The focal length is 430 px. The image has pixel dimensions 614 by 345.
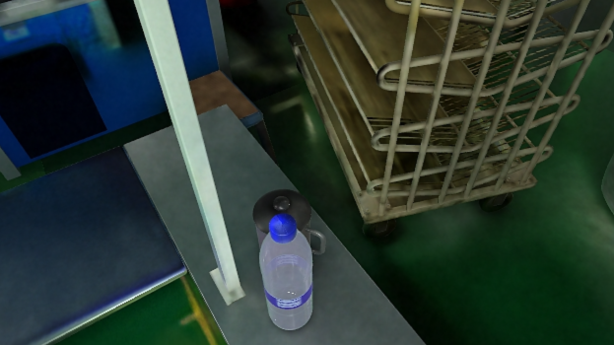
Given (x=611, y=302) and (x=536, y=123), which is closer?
(x=536, y=123)

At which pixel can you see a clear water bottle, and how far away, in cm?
[281, 286], 53.2 cm

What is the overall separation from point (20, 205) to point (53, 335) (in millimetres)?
288

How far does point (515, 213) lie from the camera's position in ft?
5.445

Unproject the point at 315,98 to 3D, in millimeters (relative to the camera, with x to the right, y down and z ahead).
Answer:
(37, -315, 1831)

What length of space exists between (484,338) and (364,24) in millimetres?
1024

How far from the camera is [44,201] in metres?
0.807

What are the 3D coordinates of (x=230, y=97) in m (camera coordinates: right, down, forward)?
(-0.246, -0.241, 1.385)

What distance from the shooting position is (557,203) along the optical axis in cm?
168.9

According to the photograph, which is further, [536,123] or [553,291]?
[553,291]

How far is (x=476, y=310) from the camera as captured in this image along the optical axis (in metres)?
1.404

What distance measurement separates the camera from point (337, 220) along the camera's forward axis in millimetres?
1648

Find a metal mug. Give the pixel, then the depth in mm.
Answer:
[322,247], 667 mm

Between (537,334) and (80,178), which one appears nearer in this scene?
(80,178)

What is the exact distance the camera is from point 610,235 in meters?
1.590

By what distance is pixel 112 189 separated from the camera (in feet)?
2.703

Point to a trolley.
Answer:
[380, 69]

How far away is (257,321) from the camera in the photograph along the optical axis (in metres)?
0.649

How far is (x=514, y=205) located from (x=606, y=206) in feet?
1.152

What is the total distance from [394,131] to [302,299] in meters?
0.664
